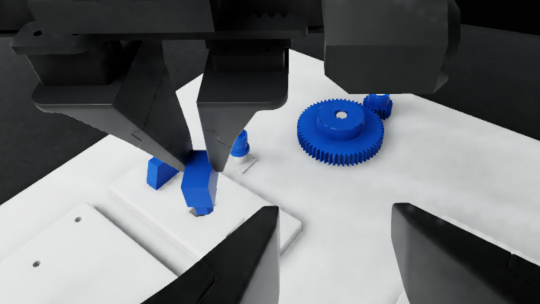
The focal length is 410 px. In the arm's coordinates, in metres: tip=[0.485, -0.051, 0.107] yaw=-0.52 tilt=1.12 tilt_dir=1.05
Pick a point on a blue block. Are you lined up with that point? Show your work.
Blue block: pixel (196, 166)
Going straight down, the gripper lands: below the picture
Error right in the picture ~ -0.053 m
Error up in the picture ~ 0.065 m
Picture right, in the arm's axes = (cos(yaw), sin(yaw)) = (cos(-0.52), sin(-0.52)) = (0.868, -0.497)
Picture up, in the arm's axes = (-sin(yaw), cos(yaw)) = (0.497, 0.868)
Move = error right * picture right + error up * picture up = -0.053 * (0.868, -0.497) + 0.065 * (0.497, 0.868) = (-0.014, 0.083) m
Goal = tip + move = (0.485, -0.051) + (-0.014, 0.083) = (0.471, 0.032) m
Length of the move = sqrt((-0.014)**2 + 0.083**2) = 0.084 m
Lined up (within 0.02 m)? 0.084 >= 0.02, so no
